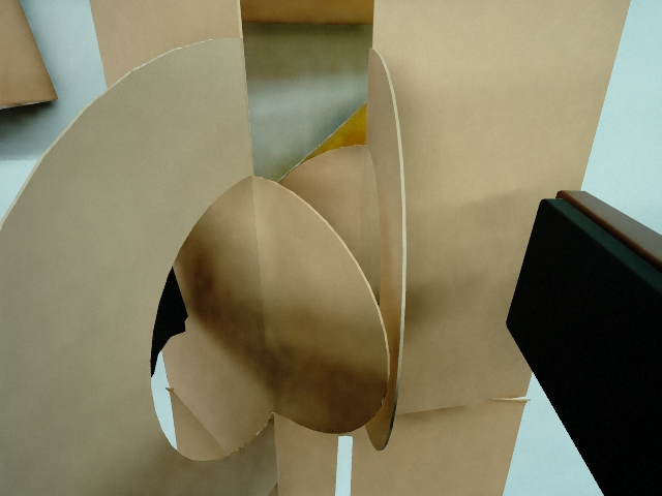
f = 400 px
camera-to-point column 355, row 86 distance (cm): 15.1
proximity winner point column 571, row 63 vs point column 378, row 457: point column 571, row 63
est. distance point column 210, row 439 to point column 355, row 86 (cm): 12.6
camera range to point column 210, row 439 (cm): 10.4
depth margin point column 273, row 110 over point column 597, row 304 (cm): 10.6
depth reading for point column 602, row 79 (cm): 7.5
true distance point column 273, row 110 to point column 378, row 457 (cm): 12.3
